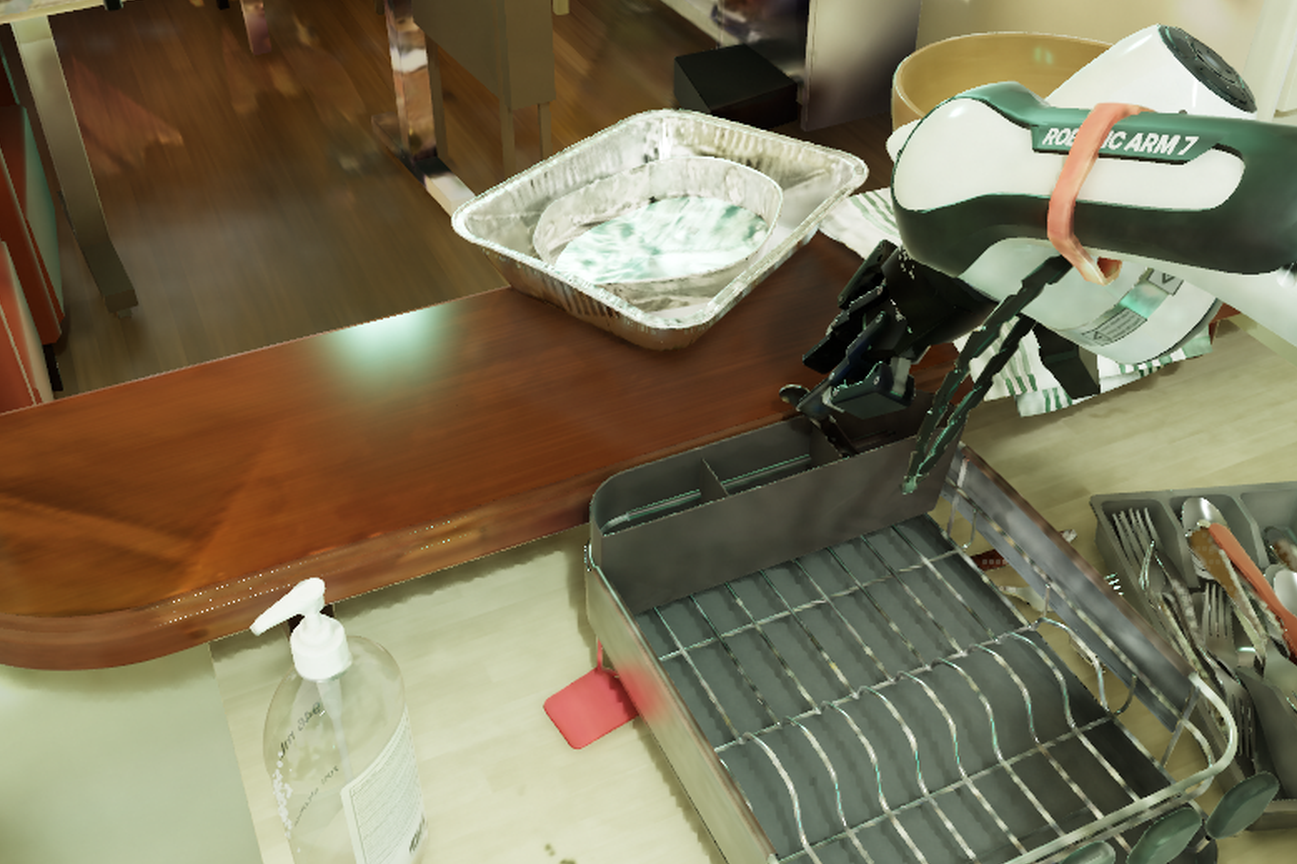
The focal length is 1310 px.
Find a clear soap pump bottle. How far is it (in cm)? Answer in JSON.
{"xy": [338, 811], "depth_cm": 76.4}
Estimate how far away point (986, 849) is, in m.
0.867
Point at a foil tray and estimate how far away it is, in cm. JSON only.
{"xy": [498, 227], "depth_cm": 114.3}
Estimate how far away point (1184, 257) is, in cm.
51.2
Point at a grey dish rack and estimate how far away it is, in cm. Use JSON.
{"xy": [928, 774], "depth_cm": 91.1}
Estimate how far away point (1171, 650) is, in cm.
86.3
